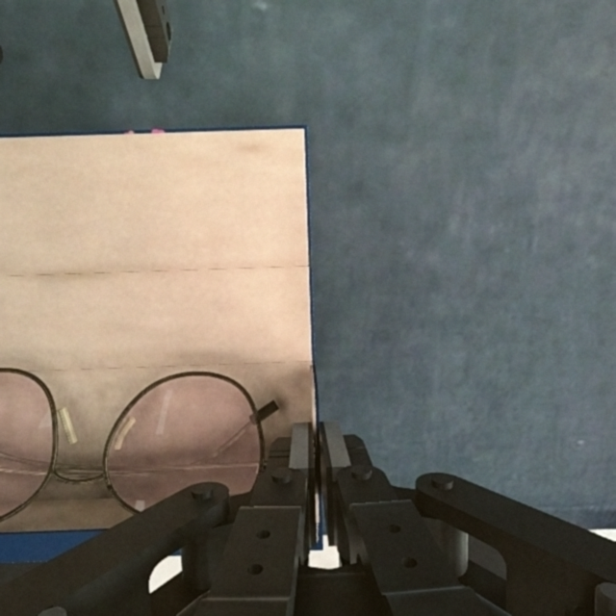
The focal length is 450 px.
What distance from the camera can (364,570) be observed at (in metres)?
0.080

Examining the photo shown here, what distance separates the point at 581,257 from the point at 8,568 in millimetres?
573

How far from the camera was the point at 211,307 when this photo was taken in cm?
17.4

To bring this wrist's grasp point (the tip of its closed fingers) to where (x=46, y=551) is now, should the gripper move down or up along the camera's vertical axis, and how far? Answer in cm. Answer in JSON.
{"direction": "down", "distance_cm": 3.0}

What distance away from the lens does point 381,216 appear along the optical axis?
22.1cm

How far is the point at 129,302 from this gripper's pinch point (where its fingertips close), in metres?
0.091

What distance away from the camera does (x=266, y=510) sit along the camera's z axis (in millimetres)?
87

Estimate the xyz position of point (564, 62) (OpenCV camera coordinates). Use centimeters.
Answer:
(12.2, -11.7, 21.4)

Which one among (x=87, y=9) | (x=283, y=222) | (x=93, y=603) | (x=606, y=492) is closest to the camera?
(x=93, y=603)

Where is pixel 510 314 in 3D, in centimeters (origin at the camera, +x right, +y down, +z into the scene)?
(10.2, 0.3, 22.7)

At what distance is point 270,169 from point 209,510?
119mm

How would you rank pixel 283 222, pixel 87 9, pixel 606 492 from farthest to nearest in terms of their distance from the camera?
pixel 606 492 → pixel 87 9 → pixel 283 222

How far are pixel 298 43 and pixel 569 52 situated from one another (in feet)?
0.420

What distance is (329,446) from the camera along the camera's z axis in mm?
130

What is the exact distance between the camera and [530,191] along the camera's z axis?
0.724ft

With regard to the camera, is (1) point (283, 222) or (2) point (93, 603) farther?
(1) point (283, 222)

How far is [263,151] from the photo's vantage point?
0.551 ft

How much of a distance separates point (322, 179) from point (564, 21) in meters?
0.134

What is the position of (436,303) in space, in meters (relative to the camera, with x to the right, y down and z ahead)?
(0.064, -0.002, 0.226)

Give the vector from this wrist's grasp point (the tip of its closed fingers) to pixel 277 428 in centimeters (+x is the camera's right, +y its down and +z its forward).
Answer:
(-1.5, -0.1, 3.1)

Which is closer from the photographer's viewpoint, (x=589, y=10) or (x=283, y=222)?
(x=283, y=222)

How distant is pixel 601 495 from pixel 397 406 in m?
0.120

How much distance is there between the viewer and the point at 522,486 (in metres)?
0.238

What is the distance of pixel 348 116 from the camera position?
215 millimetres

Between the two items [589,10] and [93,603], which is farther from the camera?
[589,10]

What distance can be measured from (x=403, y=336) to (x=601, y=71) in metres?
0.157

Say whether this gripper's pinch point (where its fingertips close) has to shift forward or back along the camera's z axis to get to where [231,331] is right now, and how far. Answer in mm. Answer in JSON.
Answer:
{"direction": "forward", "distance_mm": 27}
